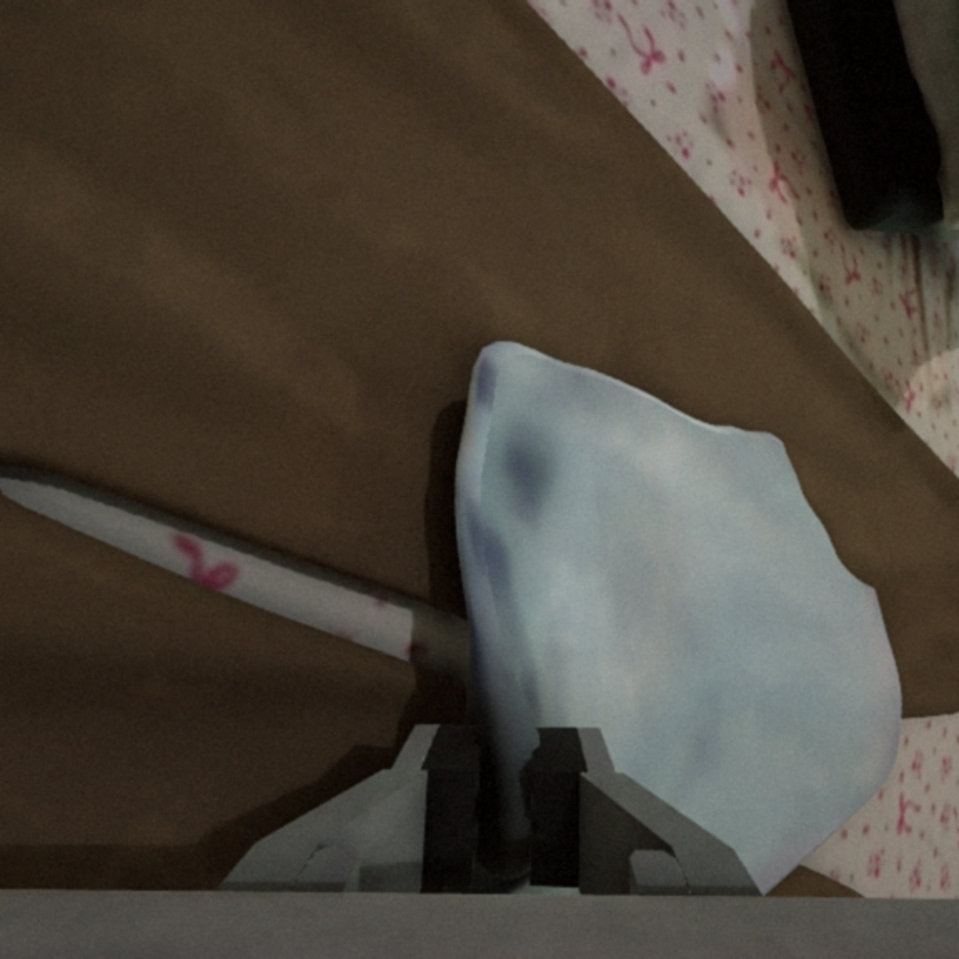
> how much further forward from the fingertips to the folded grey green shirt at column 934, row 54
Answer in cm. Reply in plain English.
Moving straight along its axis, the tool tip reaches the level of the folded grey green shirt at column 934, row 54 after 9.5 centimeters.
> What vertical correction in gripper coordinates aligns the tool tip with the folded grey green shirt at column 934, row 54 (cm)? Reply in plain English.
The up/down move of the end effector in its own frame that lines it up with the folded grey green shirt at column 934, row 54 is 31.2 centimeters up.
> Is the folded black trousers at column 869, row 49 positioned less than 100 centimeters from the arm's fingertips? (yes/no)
yes
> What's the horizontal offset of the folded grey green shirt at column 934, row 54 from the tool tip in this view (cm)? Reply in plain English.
The side offset from the fingertips to the folded grey green shirt at column 934, row 54 works out to 23.3 centimeters right.
